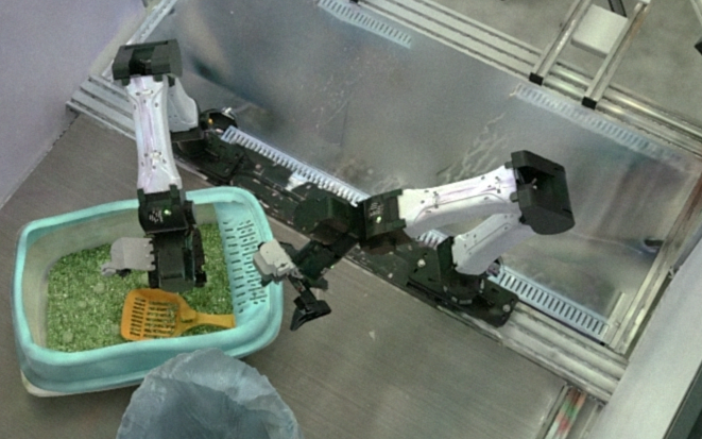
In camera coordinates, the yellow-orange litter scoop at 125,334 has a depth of 1.69 m.
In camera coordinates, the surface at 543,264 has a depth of 1.76 m.
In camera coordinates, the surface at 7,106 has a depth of 1.80 m.
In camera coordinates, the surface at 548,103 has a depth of 1.91 m.
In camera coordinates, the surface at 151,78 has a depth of 1.44 m.
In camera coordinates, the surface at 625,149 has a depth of 1.86 m.
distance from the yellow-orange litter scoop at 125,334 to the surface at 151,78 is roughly 0.51 m
